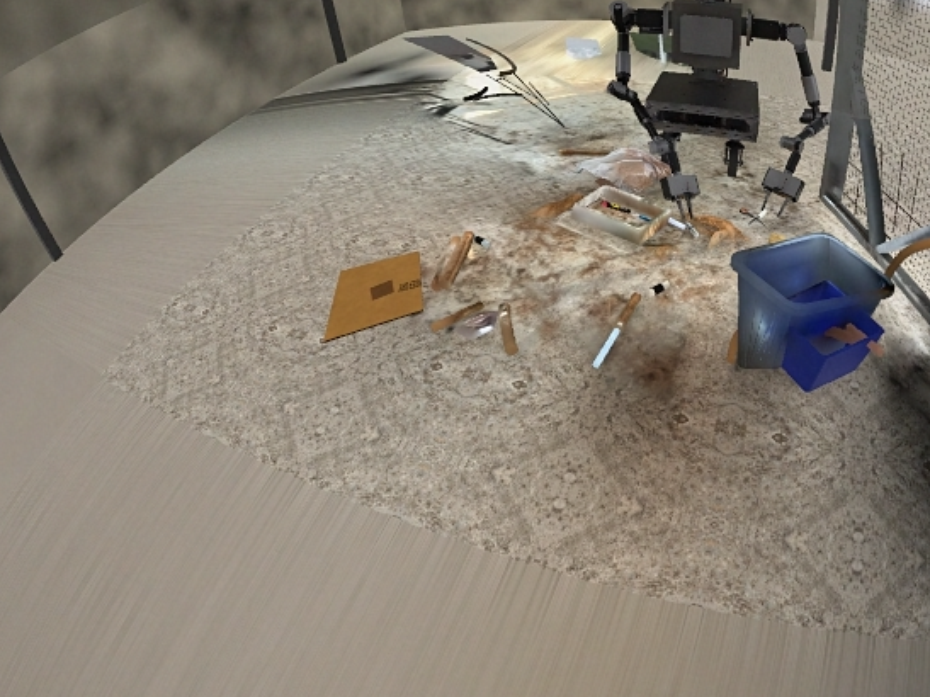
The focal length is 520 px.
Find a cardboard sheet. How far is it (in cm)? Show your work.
Pixel: (376, 284)
Endpoints: (331, 307), (421, 278)
Span in pixels = sqrt((421 - 331)^2 + (307 - 278)^2) = 95 px
Physical span: about 35.4 cm
Distance = focal length * physical span / span in pixels = 520 * 35.4 / 95 = 193.8 cm
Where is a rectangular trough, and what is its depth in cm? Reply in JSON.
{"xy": [580, 211], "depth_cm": 204.2}
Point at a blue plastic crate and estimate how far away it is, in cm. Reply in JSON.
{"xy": [806, 376], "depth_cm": 132.4}
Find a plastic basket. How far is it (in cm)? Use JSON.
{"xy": [764, 305], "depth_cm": 135.2}
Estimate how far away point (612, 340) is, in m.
1.560
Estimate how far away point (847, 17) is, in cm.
132.6
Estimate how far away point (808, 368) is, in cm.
130.0
